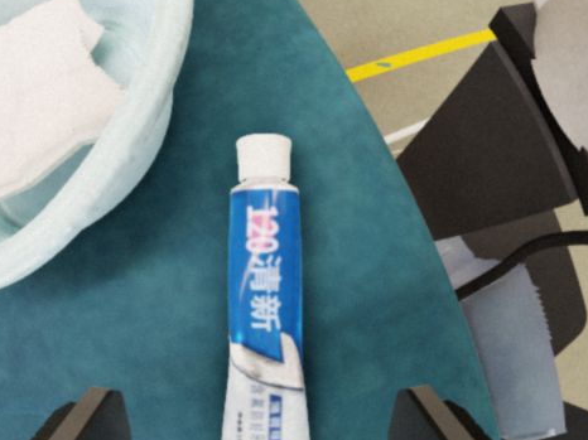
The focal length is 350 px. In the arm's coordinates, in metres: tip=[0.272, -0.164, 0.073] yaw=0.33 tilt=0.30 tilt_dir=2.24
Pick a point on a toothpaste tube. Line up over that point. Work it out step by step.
Toothpaste tube: pixel (261, 411)
Spot straight below the gripper: (277, 348)
Gap right in the picture ≈ -0.008 m
Gap up in the picture ≈ -0.035 m
Picture right, in the arm's axes = (cos(yaw), sin(yaw)) = (cos(0.33), sin(0.33)) = (0.946, 0.324)
Picture up, in the arm's axes = (-sin(yaw), cos(yaw)) = (-0.324, 0.946)
Move = gap right * picture right + gap up * picture up = -0.008 * (0.946, 0.324) + (-0.035) * (-0.324, 0.946) = (0.004, -0.036) m
Target = tip + move = (0.272, -0.164) + (0.004, -0.036) = (0.276, -0.200) m
Distance to move = sqrt(0.004^2 + (-0.036)^2) = 0.036 m
Lined up to begin with (within 0.02 m)? 0.036 >= 0.02, so no
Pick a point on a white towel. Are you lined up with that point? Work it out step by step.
White towel: pixel (6, 126)
Spot straight below the gripper: (277, 348)
Gap right in the picture ≈ -0.162 m
Gap up in the picture ≈ 0.118 m
Picture right, in the arm's axes = (cos(yaw), sin(yaw)) = (cos(0.33), sin(0.33)) = (0.946, 0.324)
Picture up, in the arm's axes = (-sin(yaw), cos(yaw)) = (-0.324, 0.946)
Move = gap right * picture right + gap up * picture up = -0.162 * (0.946, 0.324) + 0.118 * (-0.324, 0.946) = (-0.191, 0.059) m
Target = tip + move = (0.272, -0.164) + (-0.191, 0.059) = (0.081, -0.105) m
Distance to move = sqrt((-0.191)^2 + 0.059^2) = 0.200 m
Lined up (within 0.02 m)? 0.200 >= 0.02, so no
